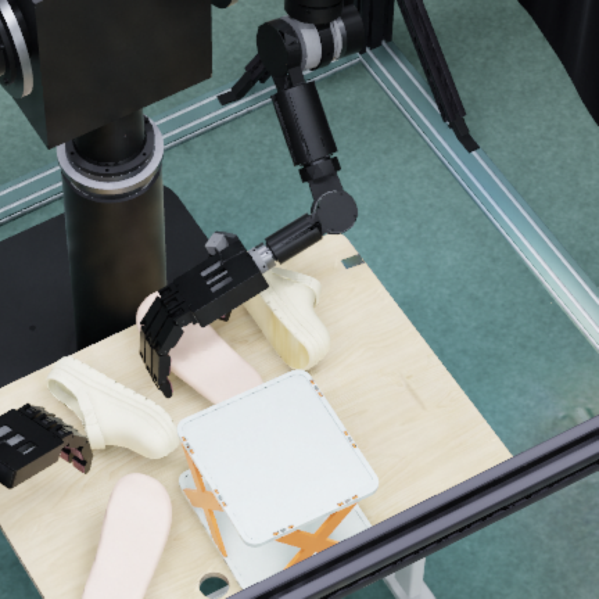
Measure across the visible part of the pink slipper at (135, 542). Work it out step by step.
Actual size ≈ 10.3 cm
Endpoints: (101, 533), (163, 550)
Apparent size = √((163 - 101)² + (550 - 533)²) = 64 px
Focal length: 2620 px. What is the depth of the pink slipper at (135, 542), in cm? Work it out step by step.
Distance from the camera = focal length · actual size / apparent size = 2620 · 10.3 / 64 = 421.7 cm
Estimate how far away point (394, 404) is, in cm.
441.8
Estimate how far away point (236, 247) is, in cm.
433.1
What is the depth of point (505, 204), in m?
5.421
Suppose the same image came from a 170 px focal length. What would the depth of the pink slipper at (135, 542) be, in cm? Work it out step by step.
Distance from the camera = focal length · actual size / apparent size = 170 · 10.3 / 64 = 27.4 cm
